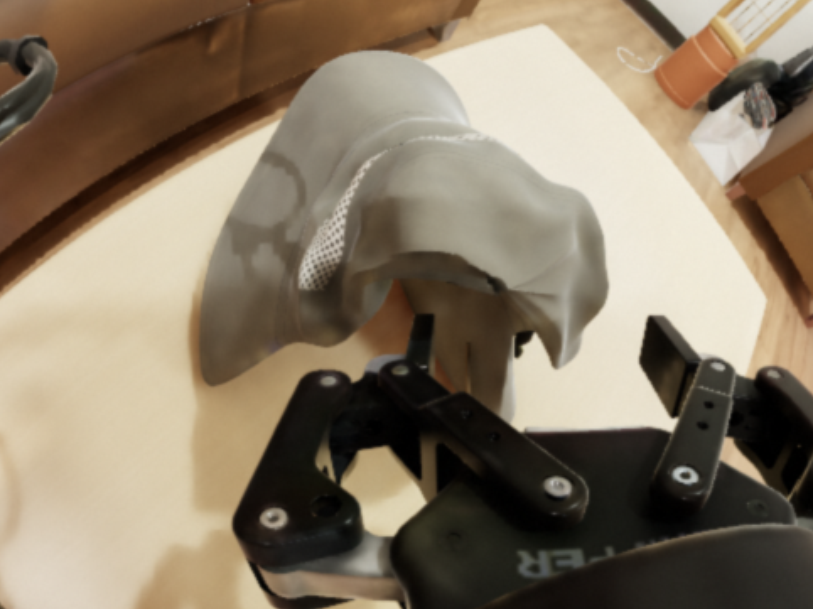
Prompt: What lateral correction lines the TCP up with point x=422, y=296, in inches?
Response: Left: 2.2in

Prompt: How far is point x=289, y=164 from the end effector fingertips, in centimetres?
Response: 15.0cm

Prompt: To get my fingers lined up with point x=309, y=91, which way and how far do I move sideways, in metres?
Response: Left: 0.116m

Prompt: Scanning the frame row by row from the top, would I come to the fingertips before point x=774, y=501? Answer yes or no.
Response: Yes

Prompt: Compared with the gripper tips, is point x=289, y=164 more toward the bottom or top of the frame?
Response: Top

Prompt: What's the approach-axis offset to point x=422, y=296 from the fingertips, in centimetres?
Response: 11.2cm

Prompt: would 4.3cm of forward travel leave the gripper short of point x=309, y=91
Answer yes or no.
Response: Yes

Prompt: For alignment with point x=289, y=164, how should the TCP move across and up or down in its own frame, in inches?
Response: Left: 4.7in, then up: 2.3in

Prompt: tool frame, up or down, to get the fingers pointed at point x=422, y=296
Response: Down

